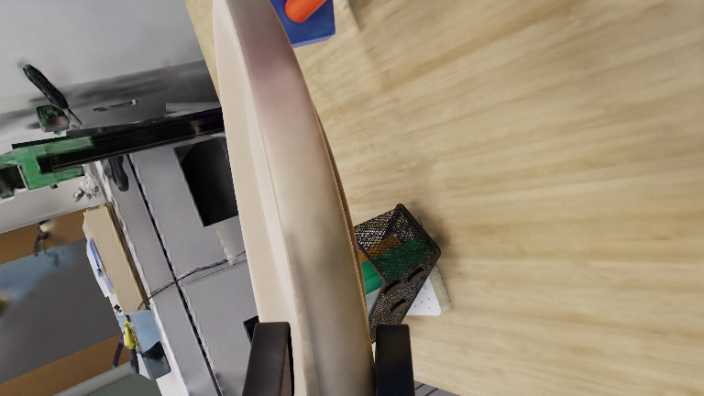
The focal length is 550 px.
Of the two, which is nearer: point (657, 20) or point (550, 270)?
point (657, 20)

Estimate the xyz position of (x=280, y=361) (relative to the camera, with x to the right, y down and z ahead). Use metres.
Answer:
(-0.014, 0.031, 0.104)

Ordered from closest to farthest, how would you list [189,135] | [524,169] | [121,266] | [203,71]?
[524,169] → [189,135] → [121,266] → [203,71]

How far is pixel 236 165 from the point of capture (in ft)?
0.823

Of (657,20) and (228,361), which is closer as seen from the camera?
(657,20)

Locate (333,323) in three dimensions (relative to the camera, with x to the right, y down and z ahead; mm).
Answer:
(-4, 24, 103)

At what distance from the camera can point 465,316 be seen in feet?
1.574

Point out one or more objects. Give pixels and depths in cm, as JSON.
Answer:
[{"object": "small white book", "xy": [439, 303], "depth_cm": 48.1}, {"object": "black mesh organizer", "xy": [397, 309], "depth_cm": 49.3}]

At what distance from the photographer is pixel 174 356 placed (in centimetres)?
114.5

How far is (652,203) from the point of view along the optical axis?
0.306 metres

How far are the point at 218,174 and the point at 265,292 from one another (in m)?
1.248

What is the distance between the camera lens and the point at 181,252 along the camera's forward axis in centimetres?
119.4

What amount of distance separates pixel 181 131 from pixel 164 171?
0.224 m

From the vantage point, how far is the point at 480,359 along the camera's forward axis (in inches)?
18.95

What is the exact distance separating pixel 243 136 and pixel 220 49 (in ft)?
0.125

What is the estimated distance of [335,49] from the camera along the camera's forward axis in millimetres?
510

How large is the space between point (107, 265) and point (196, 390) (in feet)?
1.053

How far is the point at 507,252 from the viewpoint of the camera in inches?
16.21
